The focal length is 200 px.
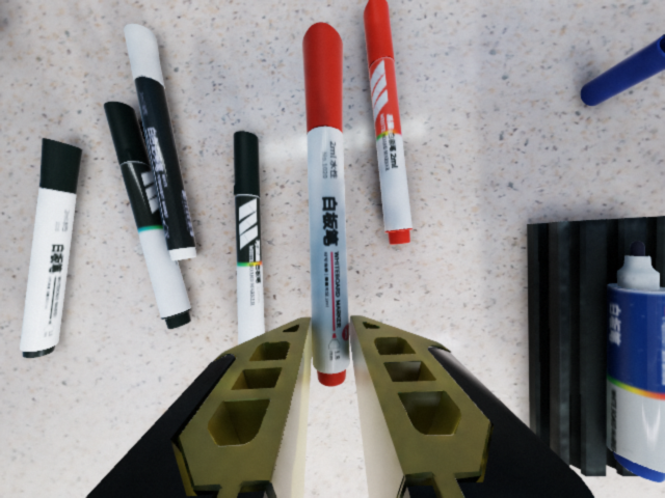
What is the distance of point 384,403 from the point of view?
0.140ft

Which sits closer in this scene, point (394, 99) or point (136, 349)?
point (394, 99)

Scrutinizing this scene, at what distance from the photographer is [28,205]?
145 mm

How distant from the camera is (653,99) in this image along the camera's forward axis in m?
0.126

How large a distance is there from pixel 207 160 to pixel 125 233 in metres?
0.078

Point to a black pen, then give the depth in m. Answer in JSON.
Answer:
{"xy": [162, 180], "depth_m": 0.125}

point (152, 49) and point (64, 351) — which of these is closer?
point (152, 49)

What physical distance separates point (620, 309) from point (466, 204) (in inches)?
3.52

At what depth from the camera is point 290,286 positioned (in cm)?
14.0

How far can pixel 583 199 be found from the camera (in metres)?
0.130

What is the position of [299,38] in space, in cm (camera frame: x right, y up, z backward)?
(-2.1, 13.7, -13.3)

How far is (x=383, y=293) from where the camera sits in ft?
0.453

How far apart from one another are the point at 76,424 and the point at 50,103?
0.232m

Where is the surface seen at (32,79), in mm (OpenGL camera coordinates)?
(-207, 117, -141)

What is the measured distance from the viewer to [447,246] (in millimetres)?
135

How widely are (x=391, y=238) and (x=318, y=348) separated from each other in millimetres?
75

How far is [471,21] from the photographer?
128mm
